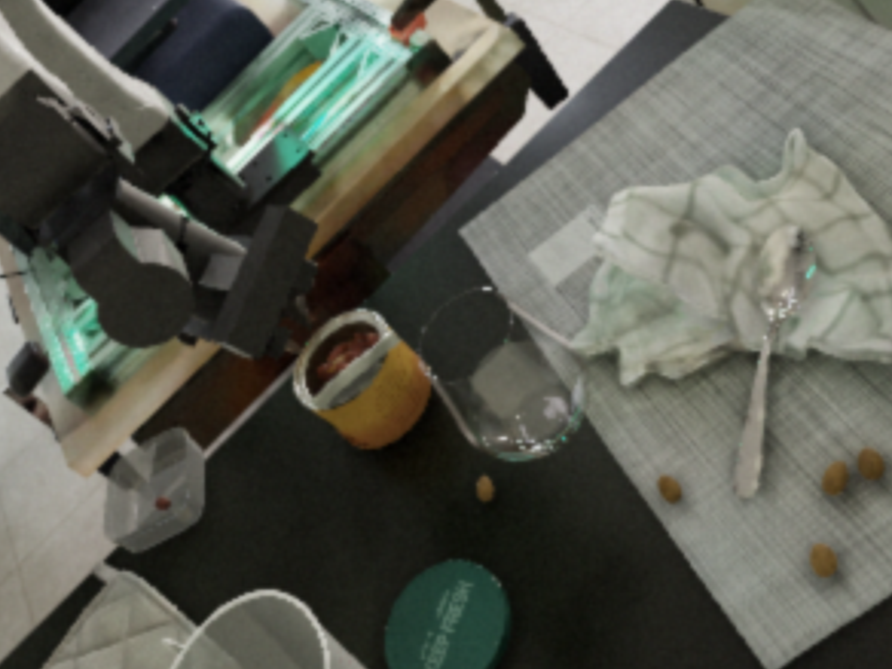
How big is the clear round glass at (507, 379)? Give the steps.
Physical size ≈ 11.5 cm
Edge pixels: (437, 308), (567, 439)
Size in the image = √((567 - 437)² + (439 - 308)²) = 185 px
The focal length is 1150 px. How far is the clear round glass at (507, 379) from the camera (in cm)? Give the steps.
Distance from the camera = focal length × physical size / size in the image = 1150 × 11.5 / 185 = 71.5 cm
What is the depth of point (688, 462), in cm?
69.2
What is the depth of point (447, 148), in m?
1.158
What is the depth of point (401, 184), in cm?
115.5
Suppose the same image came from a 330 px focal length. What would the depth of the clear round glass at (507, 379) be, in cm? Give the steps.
Distance from the camera = focal length × physical size / size in the image = 330 × 11.5 / 185 = 20.5 cm
